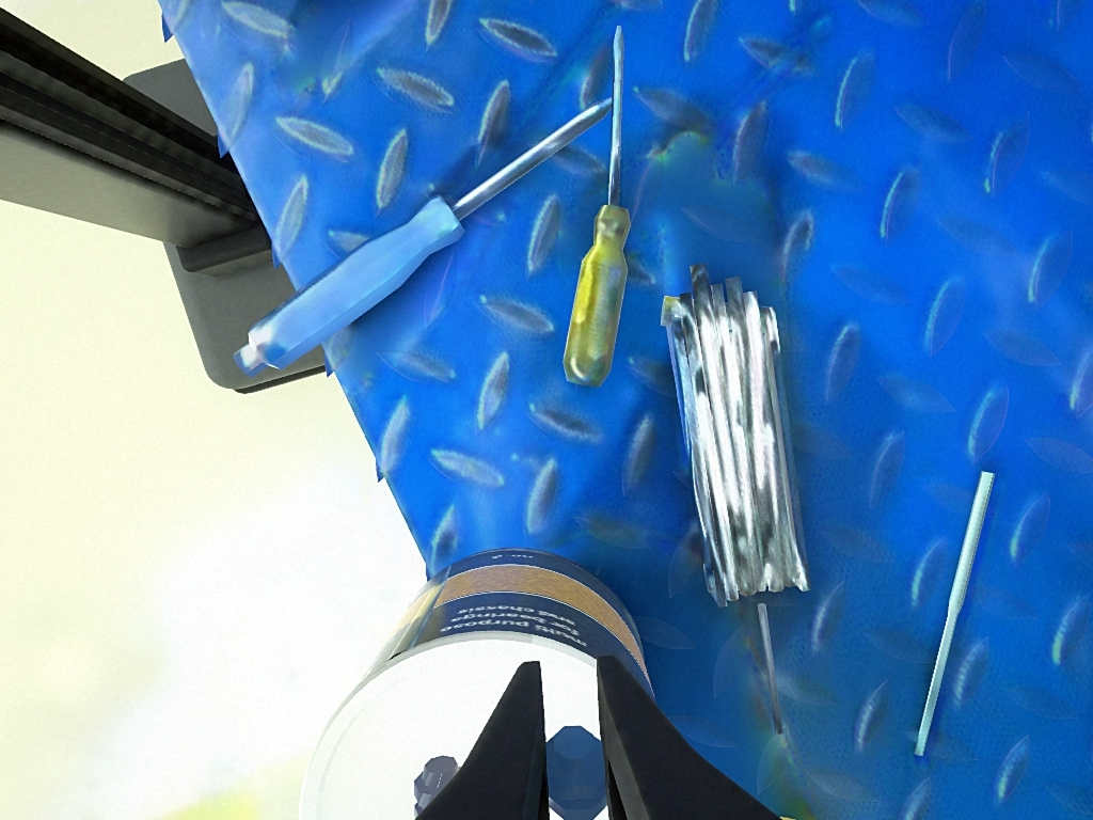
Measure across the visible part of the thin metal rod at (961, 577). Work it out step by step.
Actual size ~ 11.7 cm
Edge pixels: (917, 754), (988, 472)
Apparent size = sqrt((988 - 917)**2 + (754 - 472)**2) = 291 px
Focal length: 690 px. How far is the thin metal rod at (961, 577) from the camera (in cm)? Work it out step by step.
Distance = focal length * actual size / apparent size = 690 * 11.7 / 291 = 27.7 cm
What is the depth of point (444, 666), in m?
0.180
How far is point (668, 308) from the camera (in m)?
0.247
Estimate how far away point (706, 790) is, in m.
0.066
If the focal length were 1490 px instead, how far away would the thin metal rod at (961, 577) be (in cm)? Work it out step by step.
Distance = focal length * actual size / apparent size = 1490 * 11.7 / 291 = 59.9 cm
